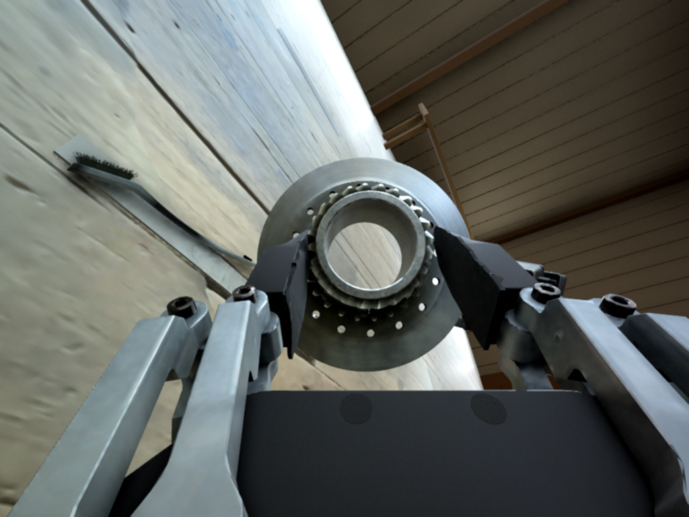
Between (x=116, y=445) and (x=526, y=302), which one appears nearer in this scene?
(x=116, y=445)

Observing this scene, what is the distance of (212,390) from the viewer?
0.038 metres

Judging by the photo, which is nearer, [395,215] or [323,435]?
[323,435]

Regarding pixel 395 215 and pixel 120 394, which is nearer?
pixel 120 394

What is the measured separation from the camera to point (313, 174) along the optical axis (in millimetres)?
150

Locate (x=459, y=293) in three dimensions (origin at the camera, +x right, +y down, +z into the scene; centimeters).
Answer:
(3.8, 1.2, 9.5)

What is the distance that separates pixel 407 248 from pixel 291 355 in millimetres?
71

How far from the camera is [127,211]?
0.938 ft

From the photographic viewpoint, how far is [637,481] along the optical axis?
3.4cm

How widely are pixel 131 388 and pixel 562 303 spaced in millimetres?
72

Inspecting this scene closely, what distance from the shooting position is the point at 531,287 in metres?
0.071

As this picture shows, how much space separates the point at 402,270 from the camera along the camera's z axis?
0.134m

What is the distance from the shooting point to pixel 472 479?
34 mm

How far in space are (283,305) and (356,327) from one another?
0.224 feet

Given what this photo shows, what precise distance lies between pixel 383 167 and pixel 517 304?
102 mm

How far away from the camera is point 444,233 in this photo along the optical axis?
0.363 feet

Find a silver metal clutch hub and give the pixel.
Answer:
(330, 221)

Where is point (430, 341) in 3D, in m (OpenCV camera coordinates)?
(0.041, 0.040, 0.137)
